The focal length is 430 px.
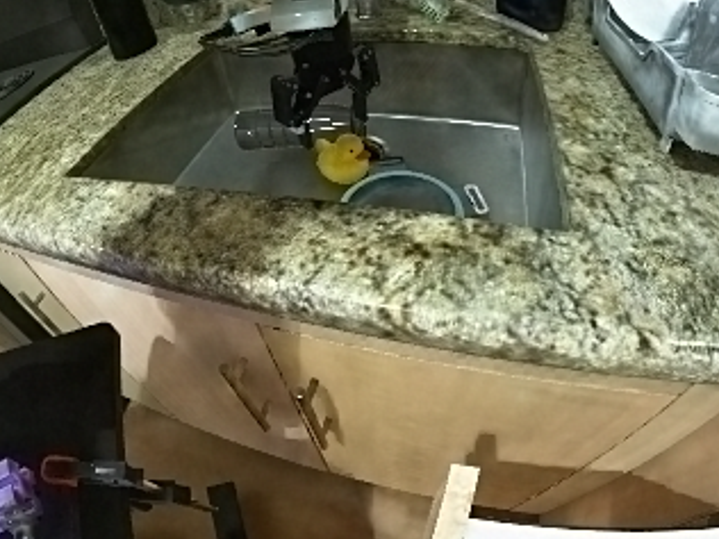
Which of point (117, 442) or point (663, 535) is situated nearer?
point (663, 535)

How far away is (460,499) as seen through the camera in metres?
0.222

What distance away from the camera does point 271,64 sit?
654mm

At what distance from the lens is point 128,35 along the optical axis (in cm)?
60.8

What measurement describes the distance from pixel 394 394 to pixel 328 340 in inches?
4.22

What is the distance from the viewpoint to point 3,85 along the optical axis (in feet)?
2.306

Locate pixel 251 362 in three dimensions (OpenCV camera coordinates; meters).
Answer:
(-0.124, 0.110, 0.478)

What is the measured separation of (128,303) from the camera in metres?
0.462

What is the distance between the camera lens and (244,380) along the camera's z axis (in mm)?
539

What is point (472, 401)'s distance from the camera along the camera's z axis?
1.298ft

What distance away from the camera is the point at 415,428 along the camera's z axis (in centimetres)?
49.7

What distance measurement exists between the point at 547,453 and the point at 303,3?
572 mm

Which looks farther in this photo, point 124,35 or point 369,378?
point 124,35

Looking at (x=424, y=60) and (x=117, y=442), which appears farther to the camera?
(x=424, y=60)

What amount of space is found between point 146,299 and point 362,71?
0.395 m

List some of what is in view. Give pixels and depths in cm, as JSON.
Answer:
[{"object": "yellow rubber duck", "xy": [349, 167], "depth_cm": 55.3}, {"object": "cabinet door", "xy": [196, 351], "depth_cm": 50.9}]

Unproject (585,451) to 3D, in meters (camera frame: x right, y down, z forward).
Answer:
(0.281, 0.220, 0.439)

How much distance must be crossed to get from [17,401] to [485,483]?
68.9 cm
